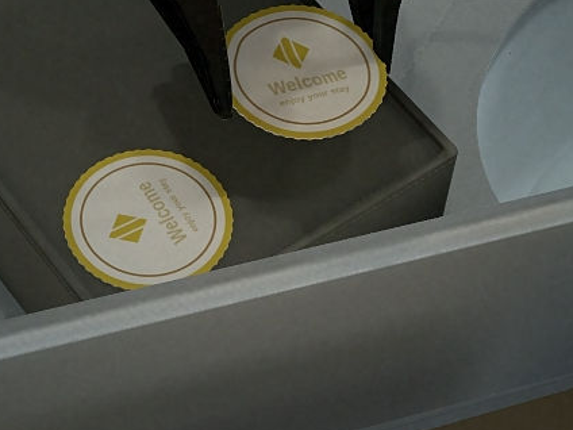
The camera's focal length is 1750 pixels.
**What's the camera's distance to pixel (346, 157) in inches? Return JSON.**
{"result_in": 33.5}

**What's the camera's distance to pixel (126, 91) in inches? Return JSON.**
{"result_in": 34.0}

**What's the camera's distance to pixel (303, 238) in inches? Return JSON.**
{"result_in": 32.2}

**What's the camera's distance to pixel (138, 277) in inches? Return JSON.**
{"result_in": 31.6}

